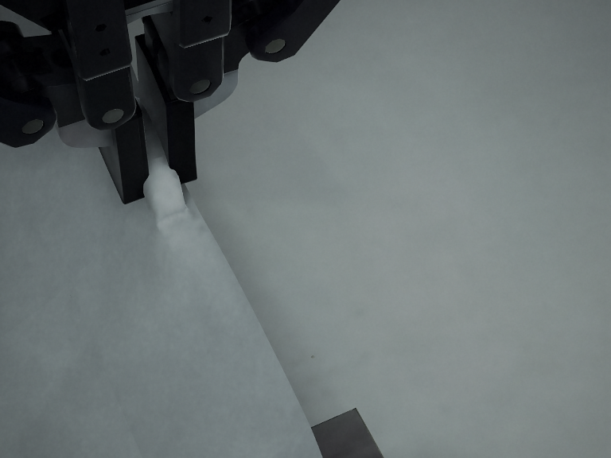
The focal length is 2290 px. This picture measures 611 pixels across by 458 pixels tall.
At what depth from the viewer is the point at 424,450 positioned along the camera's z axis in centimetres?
58.9

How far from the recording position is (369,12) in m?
0.66

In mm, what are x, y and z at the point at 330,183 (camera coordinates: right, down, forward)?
(7, -13, 632)

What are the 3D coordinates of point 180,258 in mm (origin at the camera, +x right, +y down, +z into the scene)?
(-30, 7, 551)

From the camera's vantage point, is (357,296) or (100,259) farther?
(357,296)

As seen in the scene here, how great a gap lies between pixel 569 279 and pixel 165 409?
4.98 inches

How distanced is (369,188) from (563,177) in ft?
0.18

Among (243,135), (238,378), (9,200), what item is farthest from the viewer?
(243,135)

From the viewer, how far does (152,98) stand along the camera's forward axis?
0.54 metres

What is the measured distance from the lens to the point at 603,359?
60.4cm

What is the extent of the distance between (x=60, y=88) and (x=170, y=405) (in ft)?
0.29

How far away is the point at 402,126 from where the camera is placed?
64.3 centimetres

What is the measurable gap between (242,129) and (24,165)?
2.94 inches

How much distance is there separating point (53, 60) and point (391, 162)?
0.495ft

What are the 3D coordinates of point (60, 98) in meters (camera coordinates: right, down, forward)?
(-0.055, -0.029, 0.510)

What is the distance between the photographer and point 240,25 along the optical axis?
0.51 meters

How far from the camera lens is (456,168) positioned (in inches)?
25.02

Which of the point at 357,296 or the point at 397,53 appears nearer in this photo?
the point at 357,296

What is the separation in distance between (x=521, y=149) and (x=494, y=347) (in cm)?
6.4

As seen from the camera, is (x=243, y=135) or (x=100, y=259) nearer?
(x=100, y=259)

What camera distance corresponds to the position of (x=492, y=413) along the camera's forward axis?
59.5cm

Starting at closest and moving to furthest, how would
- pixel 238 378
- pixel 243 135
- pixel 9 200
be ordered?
pixel 238 378, pixel 9 200, pixel 243 135

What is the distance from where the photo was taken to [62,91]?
508mm
